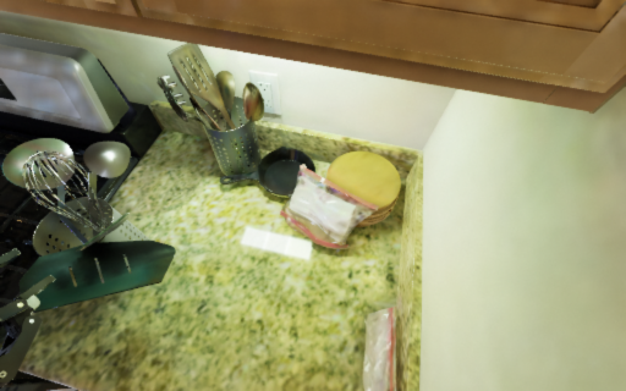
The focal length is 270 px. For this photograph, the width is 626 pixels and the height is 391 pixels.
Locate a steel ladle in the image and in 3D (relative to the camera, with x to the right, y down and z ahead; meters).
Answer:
(116, 164), at (-0.363, -0.058, 0.501)

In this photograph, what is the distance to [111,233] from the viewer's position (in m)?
0.474

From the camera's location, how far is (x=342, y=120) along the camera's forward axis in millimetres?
683

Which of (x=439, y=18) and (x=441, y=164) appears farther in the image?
(x=441, y=164)

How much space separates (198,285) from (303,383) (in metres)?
0.295

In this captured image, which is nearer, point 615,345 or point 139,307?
point 615,345

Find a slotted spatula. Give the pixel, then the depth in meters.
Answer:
[210, 95], 0.634 meters

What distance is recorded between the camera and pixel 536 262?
251mm

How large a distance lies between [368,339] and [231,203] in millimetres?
452

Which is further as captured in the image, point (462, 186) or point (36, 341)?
point (36, 341)

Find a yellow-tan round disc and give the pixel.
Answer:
(361, 180)

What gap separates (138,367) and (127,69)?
697mm

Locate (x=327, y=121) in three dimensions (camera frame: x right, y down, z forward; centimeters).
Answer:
(3.6, -19.1, 69.8)

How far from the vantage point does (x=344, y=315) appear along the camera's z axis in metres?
0.576

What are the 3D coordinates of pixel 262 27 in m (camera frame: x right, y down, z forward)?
(-0.038, -0.127, 0.205)

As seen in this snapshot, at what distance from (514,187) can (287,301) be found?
0.464 meters

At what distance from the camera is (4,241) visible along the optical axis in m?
0.658

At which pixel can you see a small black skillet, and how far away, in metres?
(280, 179), 0.753 metres

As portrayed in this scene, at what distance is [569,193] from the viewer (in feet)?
0.757

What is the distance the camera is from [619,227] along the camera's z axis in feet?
0.607

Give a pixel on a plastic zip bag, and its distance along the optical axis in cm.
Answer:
(385,337), 51.0 cm

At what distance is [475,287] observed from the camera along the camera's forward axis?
339 millimetres

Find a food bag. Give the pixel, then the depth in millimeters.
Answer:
[330, 226], 613 millimeters
